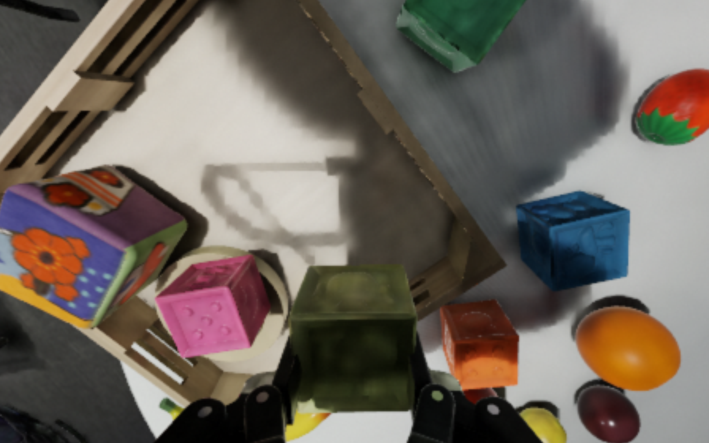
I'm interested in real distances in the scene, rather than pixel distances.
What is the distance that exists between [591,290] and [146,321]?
41.0cm

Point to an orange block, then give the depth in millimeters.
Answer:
(477, 364), 266 millimeters

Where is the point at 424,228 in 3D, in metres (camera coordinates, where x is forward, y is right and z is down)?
(0.272, 0.060, 0.006)

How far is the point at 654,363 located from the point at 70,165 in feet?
1.574

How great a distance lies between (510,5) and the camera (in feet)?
0.586

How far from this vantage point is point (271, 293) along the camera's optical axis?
0.912ft

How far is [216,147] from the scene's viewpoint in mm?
257

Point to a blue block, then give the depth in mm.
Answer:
[594, 227], 220 mm

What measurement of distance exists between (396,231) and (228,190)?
14.2 cm

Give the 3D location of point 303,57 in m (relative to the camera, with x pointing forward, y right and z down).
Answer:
(0.233, -0.036, -0.115)

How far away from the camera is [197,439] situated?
101mm

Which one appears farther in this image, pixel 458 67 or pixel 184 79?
pixel 184 79

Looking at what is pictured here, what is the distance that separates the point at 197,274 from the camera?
10.05 inches

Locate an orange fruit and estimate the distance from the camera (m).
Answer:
[624, 353], 0.242 m

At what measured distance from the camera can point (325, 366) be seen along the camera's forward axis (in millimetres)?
143

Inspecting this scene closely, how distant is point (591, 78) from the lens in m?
0.235

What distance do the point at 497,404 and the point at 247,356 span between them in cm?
25.4

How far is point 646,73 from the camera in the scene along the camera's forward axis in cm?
23.2

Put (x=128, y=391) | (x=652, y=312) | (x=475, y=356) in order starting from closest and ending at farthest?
(x=475, y=356)
(x=652, y=312)
(x=128, y=391)

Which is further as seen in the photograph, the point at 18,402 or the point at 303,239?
the point at 18,402
